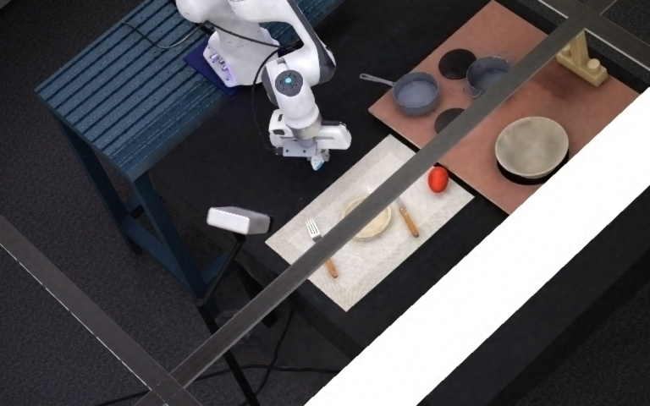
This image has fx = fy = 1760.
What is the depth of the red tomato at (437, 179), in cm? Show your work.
Actual size ≈ 6.4 cm
Opposite edges: (437, 166), (437, 192)
Size in pixels = 192 − 166 = 26 px
Depth = focal length × actual size ÷ size in pixels = 1760 × 6.4 ÷ 26 = 433.2 cm
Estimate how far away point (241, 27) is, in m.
4.540
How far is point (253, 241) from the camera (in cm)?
441.8
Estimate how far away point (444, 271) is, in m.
4.237
